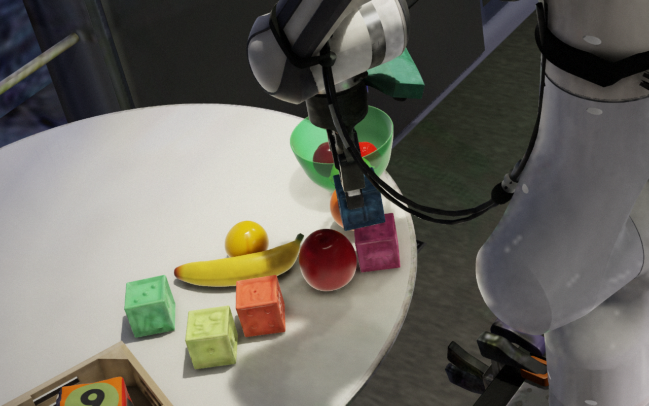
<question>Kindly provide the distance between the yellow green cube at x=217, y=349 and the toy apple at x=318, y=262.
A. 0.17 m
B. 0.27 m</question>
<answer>A</answer>
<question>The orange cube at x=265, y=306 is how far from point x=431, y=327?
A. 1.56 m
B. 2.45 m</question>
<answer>A</answer>
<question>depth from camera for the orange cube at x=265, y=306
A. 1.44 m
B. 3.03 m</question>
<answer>A</answer>
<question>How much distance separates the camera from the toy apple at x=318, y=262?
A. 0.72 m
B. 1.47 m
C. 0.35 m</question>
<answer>B</answer>
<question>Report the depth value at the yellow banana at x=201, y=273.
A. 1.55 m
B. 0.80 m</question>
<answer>A</answer>
